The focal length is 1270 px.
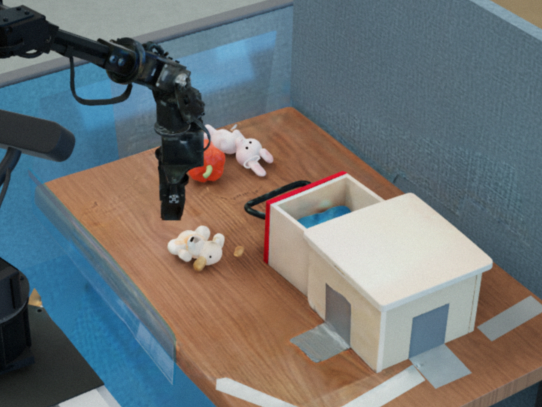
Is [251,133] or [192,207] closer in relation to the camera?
[192,207]

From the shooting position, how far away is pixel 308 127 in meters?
1.765

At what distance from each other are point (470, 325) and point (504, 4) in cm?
82.6

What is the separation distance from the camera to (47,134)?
3.356ft

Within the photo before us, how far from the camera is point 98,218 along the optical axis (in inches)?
62.09

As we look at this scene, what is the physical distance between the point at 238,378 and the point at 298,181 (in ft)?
1.056

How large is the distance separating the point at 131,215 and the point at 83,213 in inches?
2.36

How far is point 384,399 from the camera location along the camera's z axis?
132.3 cm

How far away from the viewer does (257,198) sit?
1542 mm

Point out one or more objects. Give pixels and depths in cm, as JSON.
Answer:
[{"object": "drawer cabinet", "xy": [400, 258], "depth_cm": 135.3}, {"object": "plush animal", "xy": [252, 151], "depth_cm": 166.6}]

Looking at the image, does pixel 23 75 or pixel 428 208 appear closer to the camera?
pixel 428 208

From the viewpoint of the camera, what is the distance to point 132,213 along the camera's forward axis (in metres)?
1.586

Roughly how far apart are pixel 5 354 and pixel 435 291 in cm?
45.4

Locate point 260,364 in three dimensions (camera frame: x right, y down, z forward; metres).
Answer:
(-0.012, 0.173, 1.364)

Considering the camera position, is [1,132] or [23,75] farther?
[23,75]

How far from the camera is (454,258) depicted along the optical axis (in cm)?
135.7

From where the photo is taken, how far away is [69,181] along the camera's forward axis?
1644 mm

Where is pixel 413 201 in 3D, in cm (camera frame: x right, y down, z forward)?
(16.2, -0.3, 144.1)
